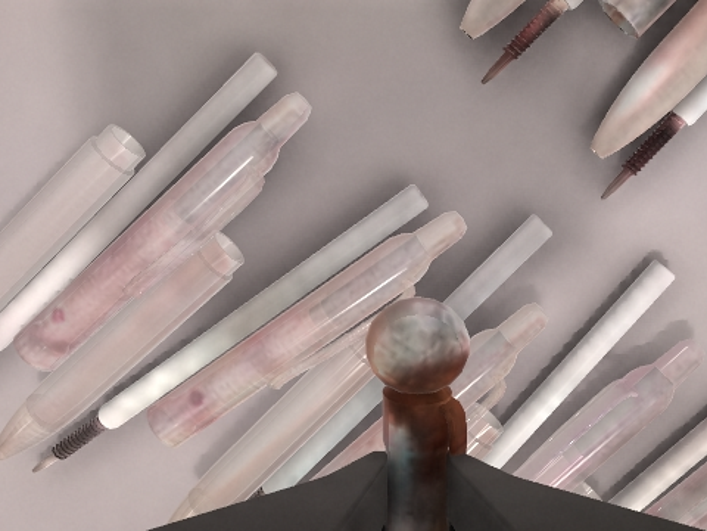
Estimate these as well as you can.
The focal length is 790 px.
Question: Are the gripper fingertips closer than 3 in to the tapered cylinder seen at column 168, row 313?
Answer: yes

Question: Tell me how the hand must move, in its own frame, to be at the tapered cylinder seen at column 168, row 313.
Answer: 2.0 in to the left / 0.9 in up / 1.2 in forward

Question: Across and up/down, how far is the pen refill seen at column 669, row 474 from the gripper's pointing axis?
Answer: 2.3 in to the right / 0.7 in down

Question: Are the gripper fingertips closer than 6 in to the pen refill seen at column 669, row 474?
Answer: yes

